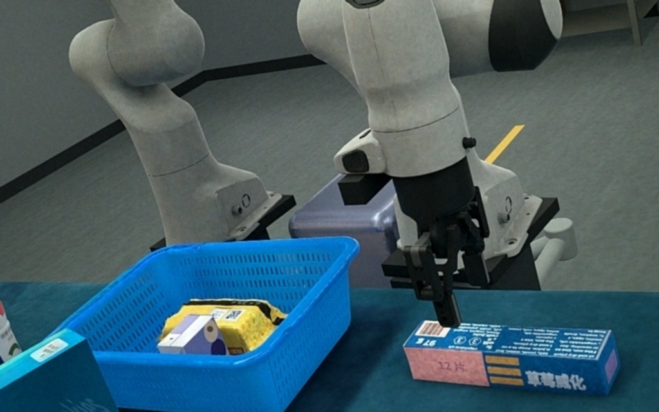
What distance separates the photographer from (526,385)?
35.63 inches

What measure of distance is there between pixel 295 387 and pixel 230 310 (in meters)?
0.155

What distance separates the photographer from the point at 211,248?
48.04 inches

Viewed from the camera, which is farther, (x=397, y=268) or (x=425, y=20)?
(x=397, y=268)

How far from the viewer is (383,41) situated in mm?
782

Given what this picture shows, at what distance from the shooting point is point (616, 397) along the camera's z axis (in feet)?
2.812

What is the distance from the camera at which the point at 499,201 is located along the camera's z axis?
117.4 cm

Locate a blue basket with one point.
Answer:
[262,373]

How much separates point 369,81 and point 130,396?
1.678ft

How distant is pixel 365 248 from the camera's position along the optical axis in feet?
4.543

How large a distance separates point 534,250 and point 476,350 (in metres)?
0.667

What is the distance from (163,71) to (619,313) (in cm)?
74.2

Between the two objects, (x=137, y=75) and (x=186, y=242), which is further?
(x=186, y=242)

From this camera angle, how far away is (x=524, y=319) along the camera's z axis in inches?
40.43

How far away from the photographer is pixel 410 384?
0.977 m

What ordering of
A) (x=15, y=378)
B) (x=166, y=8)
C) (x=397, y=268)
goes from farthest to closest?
(x=166, y=8) > (x=397, y=268) > (x=15, y=378)

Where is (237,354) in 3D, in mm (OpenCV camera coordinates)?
(-113, 181, 1095)

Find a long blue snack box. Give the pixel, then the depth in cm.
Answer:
(538, 364), 88.6 cm

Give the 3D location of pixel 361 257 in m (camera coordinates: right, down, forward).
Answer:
(0.050, 0.081, 1.399)
